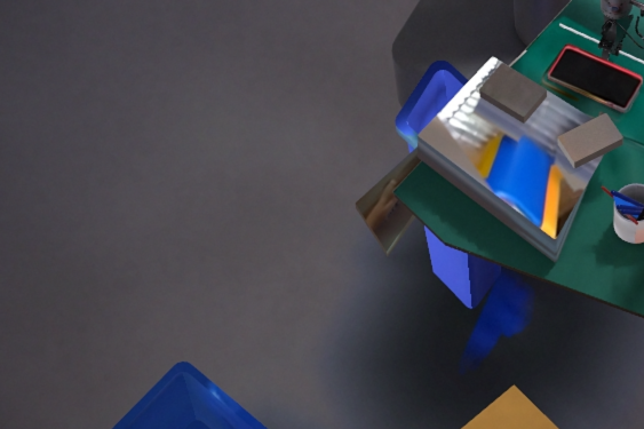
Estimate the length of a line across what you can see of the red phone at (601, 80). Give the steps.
Physical size ≈ 16.6 cm
Edge pixels: (556, 59), (635, 96)
Apparent size = √((635 - 556)² + (96 - 59)²) = 87 px
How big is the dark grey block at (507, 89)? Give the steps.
Physical size ≈ 10.5 cm
Edge pixels: (488, 78), (537, 107)
Apparent size = √((537 - 488)² + (107 - 78)²) = 57 px
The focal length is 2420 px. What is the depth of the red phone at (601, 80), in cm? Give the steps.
Depth = focal length × physical size / apparent size = 2420 × 16.6 / 87 = 461.7 cm
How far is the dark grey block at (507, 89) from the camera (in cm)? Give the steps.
Depth = focal length × physical size / apparent size = 2420 × 10.5 / 57 = 445.8 cm
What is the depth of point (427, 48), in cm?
510.6
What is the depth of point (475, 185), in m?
4.32
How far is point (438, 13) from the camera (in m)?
5.15
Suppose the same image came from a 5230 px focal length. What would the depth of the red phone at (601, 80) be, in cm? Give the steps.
Depth = focal length × physical size / apparent size = 5230 × 16.6 / 87 = 997.9 cm
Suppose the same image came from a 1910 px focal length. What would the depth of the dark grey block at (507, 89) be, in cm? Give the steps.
Depth = focal length × physical size / apparent size = 1910 × 10.5 / 57 = 351.8 cm
